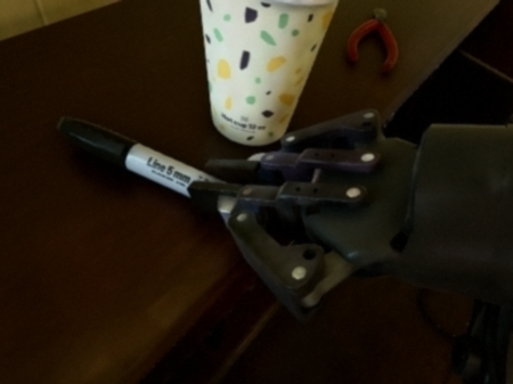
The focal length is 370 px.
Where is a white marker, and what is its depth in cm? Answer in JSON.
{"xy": [146, 158], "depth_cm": 22.4}
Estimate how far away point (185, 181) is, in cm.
22.2
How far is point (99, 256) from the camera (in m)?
0.205
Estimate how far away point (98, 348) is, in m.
0.179
